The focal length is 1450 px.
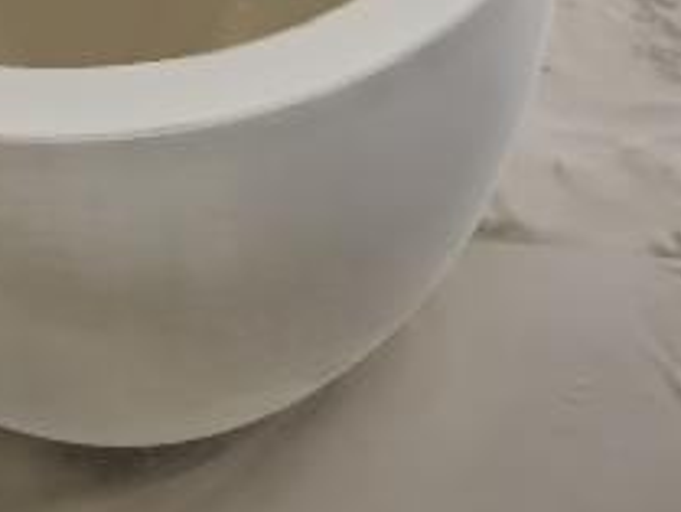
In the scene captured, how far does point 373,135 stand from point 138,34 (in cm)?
20.6

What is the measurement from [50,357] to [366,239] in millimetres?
75

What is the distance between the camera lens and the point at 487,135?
333mm

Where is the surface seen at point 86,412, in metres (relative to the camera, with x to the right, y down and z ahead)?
(-0.061, 0.037, 0.349)

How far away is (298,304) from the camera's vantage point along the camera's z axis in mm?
325

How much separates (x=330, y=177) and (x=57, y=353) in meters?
0.075

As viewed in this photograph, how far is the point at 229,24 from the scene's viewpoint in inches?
18.81

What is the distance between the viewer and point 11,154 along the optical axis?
0.272 m

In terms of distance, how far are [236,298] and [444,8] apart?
7.6cm

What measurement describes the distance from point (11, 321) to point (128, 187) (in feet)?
0.165

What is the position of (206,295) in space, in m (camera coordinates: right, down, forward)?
(-0.028, 0.008, 0.309)

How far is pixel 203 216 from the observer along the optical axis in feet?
0.951

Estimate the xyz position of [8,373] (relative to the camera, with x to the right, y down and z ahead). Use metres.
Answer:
(-0.076, 0.027, 0.332)

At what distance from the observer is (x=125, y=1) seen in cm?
47.8

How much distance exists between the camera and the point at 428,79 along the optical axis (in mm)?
298

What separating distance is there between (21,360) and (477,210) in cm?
11.8

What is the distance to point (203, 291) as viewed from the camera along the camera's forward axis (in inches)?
12.11

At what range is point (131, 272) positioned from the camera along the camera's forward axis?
0.977 ft
